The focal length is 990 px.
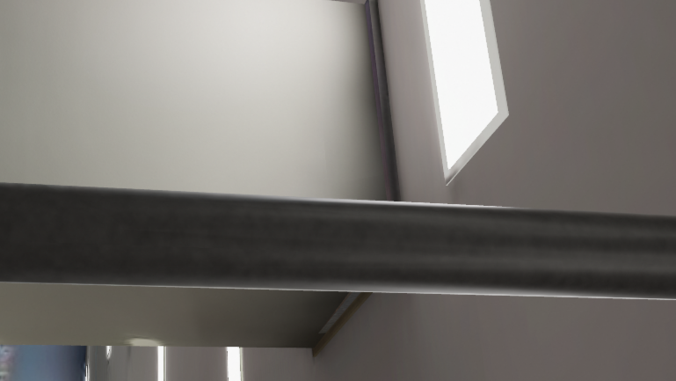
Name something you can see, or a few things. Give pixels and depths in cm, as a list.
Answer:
- dark grey pole [171, 246]: 17.7 cm

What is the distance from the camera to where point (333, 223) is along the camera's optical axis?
7.30 inches

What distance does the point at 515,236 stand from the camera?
0.637 ft

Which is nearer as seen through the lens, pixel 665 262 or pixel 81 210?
pixel 81 210

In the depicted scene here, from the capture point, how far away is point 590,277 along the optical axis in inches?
7.83

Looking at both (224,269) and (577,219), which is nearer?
(224,269)

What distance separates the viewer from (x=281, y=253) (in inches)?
7.17

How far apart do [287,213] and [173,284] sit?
0.03 meters

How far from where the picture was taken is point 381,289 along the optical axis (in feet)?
0.63

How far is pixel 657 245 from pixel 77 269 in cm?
11.5

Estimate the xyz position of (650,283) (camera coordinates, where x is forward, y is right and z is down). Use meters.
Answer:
(0.203, 0.064, 0.019)

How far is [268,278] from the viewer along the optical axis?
0.604ft

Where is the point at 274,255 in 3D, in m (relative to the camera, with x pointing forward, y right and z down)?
(0.182, -0.012, 0.012)

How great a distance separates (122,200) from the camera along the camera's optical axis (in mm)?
178

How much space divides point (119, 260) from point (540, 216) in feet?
0.27

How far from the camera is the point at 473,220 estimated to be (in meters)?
0.19
